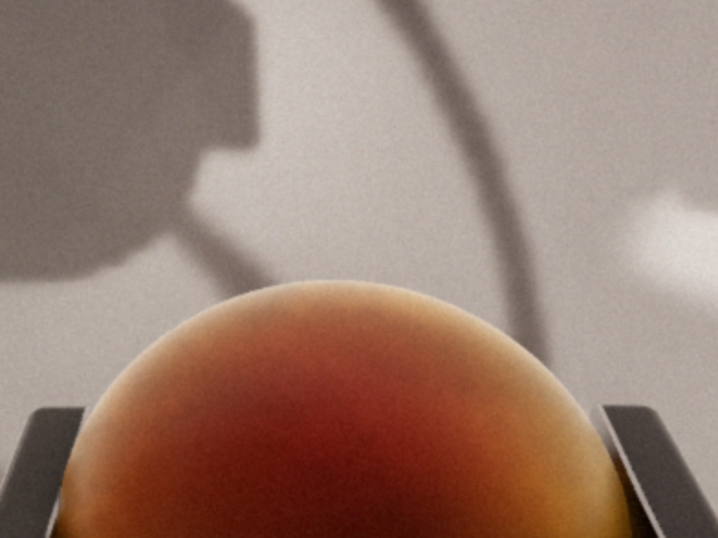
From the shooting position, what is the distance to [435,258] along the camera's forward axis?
0.20 meters

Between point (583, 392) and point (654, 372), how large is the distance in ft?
0.04

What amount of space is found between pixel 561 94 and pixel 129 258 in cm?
6.8

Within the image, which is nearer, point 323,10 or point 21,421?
point 323,10

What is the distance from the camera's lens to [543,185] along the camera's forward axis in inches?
7.72

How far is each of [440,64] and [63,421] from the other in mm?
82

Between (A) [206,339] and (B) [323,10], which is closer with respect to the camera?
(A) [206,339]

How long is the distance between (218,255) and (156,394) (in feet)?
0.28

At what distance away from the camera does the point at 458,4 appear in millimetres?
185

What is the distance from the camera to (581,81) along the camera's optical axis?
0.19 metres

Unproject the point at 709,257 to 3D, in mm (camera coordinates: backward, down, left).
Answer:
(-202, -2, -53)

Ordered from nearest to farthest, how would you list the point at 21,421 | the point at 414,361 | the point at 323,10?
the point at 414,361, the point at 323,10, the point at 21,421

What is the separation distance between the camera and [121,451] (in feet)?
0.37

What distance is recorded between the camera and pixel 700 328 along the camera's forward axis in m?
0.21

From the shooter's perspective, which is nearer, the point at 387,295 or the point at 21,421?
the point at 387,295

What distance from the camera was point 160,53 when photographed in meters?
0.18

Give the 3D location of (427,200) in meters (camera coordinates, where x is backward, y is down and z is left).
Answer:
(-0.196, -0.010, -0.010)

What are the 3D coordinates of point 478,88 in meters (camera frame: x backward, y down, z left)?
(-0.190, -0.026, -0.017)

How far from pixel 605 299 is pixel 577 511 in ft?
0.31

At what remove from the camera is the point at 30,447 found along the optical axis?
0.13 metres

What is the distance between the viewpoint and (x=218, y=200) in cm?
19.4

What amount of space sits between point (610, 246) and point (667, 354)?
21 mm

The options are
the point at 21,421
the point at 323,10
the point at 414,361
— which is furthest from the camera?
the point at 21,421
